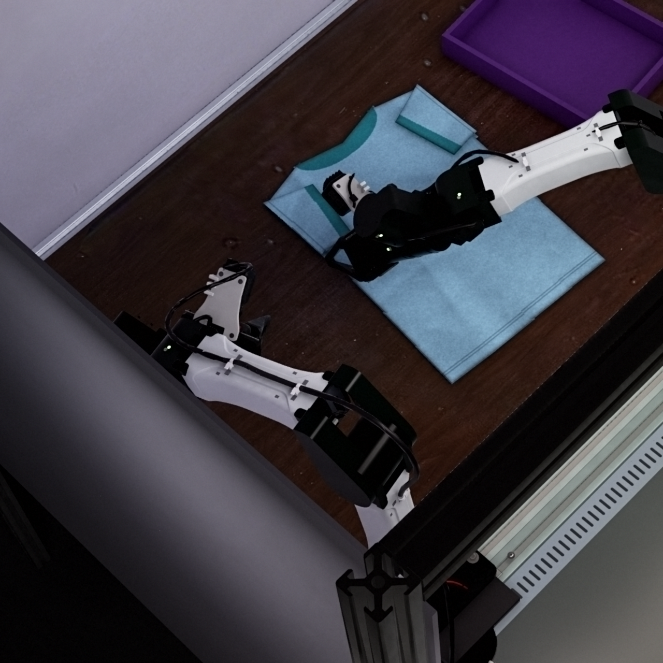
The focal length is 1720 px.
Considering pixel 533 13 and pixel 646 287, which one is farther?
pixel 533 13

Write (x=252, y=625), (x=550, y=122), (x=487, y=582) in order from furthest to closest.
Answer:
(x=550, y=122) > (x=487, y=582) > (x=252, y=625)

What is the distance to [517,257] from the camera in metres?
2.363

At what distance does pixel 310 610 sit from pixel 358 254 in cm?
86.0

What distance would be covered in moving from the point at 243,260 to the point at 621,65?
62.8 cm

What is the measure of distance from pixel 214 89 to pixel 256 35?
3.98 inches

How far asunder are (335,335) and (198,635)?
481 millimetres

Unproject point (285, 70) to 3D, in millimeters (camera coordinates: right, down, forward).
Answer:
(-68, -389, 2563)

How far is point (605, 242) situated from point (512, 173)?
0.302m

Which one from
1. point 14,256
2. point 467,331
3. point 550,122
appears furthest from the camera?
point 550,122

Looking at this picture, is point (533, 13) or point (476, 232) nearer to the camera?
point (476, 232)

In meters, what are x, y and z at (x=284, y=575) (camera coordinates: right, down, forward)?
(-0.039, 0.203, 1.430)

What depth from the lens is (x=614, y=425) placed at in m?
2.238

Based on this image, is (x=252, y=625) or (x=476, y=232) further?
(x=476, y=232)

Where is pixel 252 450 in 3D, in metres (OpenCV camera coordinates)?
(-0.057, 0.085, 1.229)

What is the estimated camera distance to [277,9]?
2547 mm

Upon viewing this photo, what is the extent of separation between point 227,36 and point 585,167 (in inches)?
25.19

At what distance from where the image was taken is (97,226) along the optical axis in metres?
2.451

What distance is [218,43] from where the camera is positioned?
2.489 m

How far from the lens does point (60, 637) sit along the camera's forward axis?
295.6 cm

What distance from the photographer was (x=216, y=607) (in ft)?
5.946

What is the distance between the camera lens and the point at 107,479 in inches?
69.79

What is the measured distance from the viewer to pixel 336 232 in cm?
240.2
